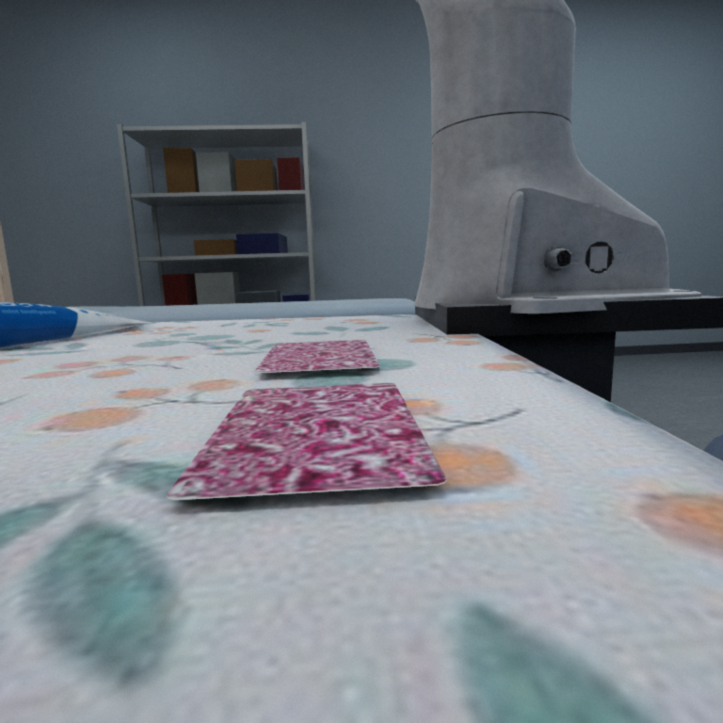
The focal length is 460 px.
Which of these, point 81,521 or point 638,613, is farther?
point 81,521

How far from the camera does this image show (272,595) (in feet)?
0.219

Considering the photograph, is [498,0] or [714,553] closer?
[714,553]

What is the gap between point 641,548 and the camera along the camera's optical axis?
75mm

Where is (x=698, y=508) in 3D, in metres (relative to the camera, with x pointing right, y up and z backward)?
(0.063, -0.028, -0.086)

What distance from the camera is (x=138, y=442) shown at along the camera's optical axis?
13.1cm

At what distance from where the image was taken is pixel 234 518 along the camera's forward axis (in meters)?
0.088

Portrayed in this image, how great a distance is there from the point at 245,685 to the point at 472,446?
0.081m

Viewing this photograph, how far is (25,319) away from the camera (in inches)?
13.27

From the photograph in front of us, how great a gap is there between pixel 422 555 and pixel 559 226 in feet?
1.051

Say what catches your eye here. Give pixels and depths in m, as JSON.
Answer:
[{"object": "pink patterned playing card", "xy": [295, 361], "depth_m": 0.225}]

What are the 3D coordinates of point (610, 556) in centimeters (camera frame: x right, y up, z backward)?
(4.0, -3.1, -7.3)

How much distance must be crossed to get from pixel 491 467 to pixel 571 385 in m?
0.089

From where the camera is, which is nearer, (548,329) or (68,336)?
(548,329)

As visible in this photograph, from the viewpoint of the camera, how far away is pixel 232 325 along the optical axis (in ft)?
1.449

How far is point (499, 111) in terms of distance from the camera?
330 mm

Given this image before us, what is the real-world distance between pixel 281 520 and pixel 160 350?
244 mm

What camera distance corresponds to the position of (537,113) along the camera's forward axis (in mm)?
330
